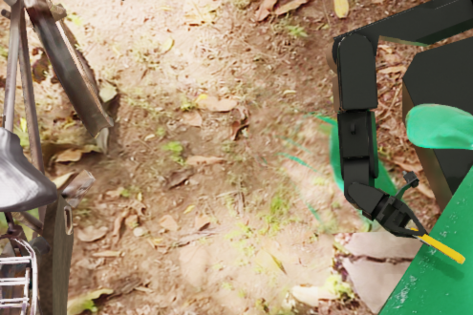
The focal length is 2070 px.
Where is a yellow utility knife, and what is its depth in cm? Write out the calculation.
Location: (429, 241)
Endpoints: (420, 236), (464, 261)
Span in pixels = sqrt((464 - 420)^2 + (261 - 236)^2) = 51 px
True span ≈ 10.9 cm
Distance from the camera = focal length * true span / span in pixels = 2070 * 10.9 / 51 = 442.4 cm
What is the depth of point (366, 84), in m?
4.540
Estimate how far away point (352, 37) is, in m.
4.535
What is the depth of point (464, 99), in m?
5.441
